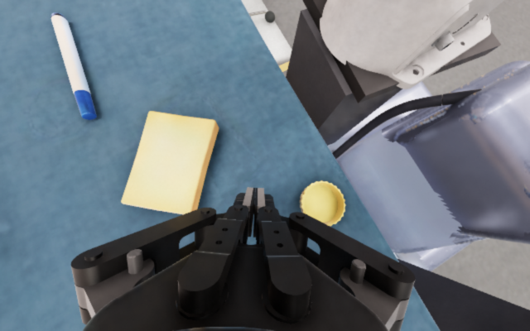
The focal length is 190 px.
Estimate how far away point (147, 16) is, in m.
0.25
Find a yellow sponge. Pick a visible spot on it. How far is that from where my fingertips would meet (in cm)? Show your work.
Where the fingertips would meet: at (254, 202), depth ≈ 15.2 cm
Yellow sponge: at (180, 144), depth ≈ 19.4 cm
Forward = object depth − fingertip depth = 19.4 − 15.2 = 4.2 cm
Right of the fingertips ≈ -7.8 cm
Down from the fingertips ≈ -5.1 cm
Total distance = √(forward² + right² + down²) = √(4.2² + (-7.8)² + (-5.1)²) = 10.2 cm
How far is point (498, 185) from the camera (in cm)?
23.8
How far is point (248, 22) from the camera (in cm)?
25.8
